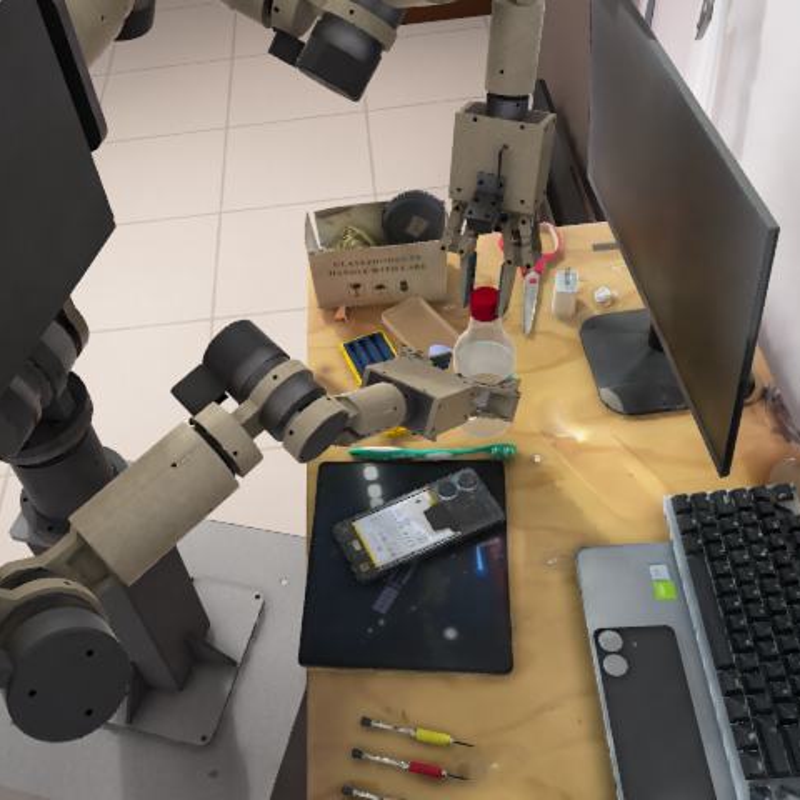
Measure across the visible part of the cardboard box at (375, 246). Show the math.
Actual span: about 14.2 cm
Edges: (372, 201), (379, 304)
Span in the image = sqrt((379 - 372)^2 + (304 - 201)^2) = 103 px
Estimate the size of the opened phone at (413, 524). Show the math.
Actual span: about 17.5 cm
Edges: (345, 556), (489, 491)
Span in the image = sqrt((489 - 345)^2 + (556 - 491)^2) = 158 px
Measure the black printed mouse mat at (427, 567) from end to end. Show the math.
Actual span: about 21.3 cm
Edges: (306, 567), (508, 567)
Span in the image = 508 - 306 = 202 px
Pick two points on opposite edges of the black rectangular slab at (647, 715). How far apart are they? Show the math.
Actual span: about 7.7 cm
Edges: (610, 722), (693, 707)
Span in the image = sqrt((693 - 610)^2 + (722 - 707)^2) = 84 px
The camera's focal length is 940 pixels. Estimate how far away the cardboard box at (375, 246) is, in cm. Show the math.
Depth = focal length * actual span / span in the image = 940 * 14.2 / 103 = 129.6 cm
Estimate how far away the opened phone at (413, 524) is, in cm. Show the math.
Depth = focal length * actual span / span in the image = 940 * 17.5 / 158 = 104.1 cm
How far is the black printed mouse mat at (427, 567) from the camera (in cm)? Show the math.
Depth = focal length * actual span / span in the image = 940 * 21.3 / 202 = 99.1 cm
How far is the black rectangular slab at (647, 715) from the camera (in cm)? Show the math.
Depth = focal length * actual span / span in the image = 940 * 7.7 / 84 = 86.2 cm
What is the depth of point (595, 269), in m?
1.276
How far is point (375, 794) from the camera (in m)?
0.845
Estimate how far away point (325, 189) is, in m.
2.741
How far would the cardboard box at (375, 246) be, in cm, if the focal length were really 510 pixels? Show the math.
Depth = focal length * actual span / span in the image = 510 * 14.2 / 103 = 70.3 cm
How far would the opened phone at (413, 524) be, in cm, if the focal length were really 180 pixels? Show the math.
Depth = focal length * actual span / span in the image = 180 * 17.5 / 158 = 19.9 cm
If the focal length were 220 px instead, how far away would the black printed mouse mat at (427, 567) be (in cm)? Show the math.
Depth = focal length * actual span / span in the image = 220 * 21.3 / 202 = 23.2 cm
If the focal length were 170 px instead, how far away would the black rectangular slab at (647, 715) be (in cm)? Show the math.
Depth = focal length * actual span / span in the image = 170 * 7.7 / 84 = 15.6 cm
